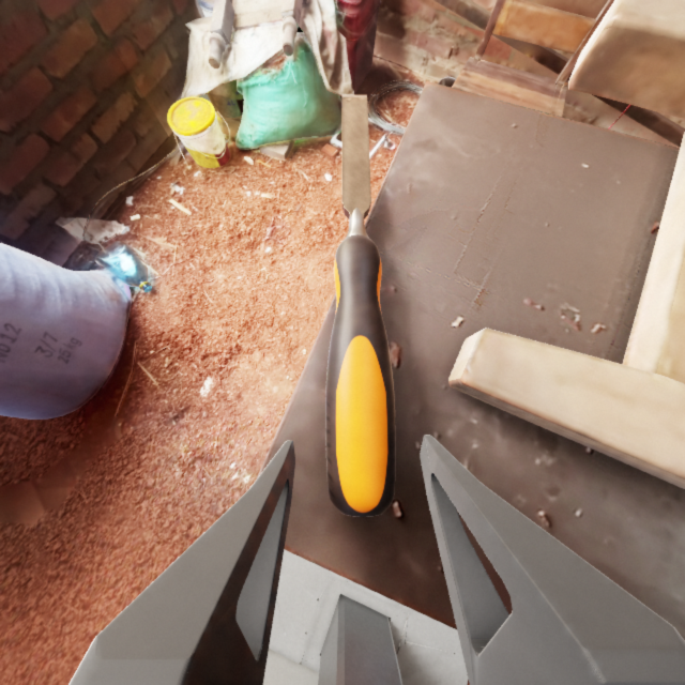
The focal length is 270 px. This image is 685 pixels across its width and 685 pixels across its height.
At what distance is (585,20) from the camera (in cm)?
80.8

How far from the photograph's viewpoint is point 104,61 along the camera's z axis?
917 mm

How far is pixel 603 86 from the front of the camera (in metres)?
0.188

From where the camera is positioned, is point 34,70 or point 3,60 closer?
point 3,60

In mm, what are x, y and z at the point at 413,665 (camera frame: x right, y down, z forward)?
(153, 695, 579)

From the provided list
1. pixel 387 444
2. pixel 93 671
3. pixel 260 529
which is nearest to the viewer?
pixel 93 671

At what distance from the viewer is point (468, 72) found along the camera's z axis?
943 mm

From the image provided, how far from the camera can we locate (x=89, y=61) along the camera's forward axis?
0.884m

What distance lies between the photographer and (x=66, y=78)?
0.855m

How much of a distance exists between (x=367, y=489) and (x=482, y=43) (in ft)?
4.693

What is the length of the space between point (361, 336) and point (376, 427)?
0.042m

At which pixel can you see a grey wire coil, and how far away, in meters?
(379, 92), 1.284 meters

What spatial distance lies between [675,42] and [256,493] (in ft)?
1.080

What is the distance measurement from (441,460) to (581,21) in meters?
1.418

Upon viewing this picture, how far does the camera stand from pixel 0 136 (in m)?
0.785

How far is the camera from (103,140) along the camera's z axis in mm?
1015

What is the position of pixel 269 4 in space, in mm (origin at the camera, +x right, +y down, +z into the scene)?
(-267, -1230, 978)

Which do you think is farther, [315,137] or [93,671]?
[315,137]

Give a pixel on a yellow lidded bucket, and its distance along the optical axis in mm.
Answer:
(200, 134), 1040 mm
